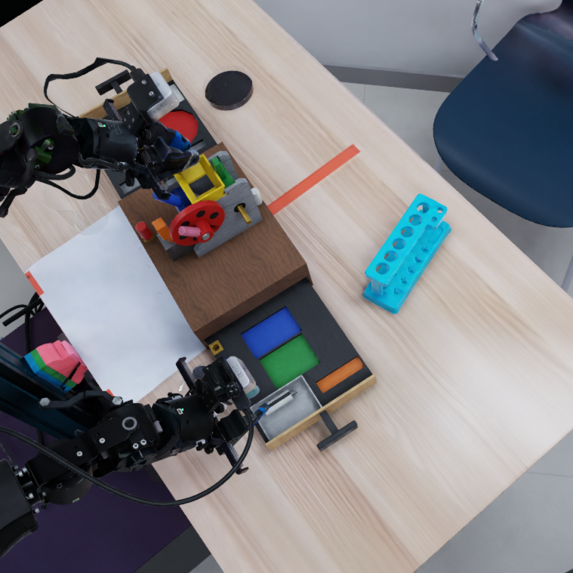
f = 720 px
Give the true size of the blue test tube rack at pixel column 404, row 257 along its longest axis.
17.1 cm.
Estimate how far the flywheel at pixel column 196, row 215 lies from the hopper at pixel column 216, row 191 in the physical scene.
4.0 cm.
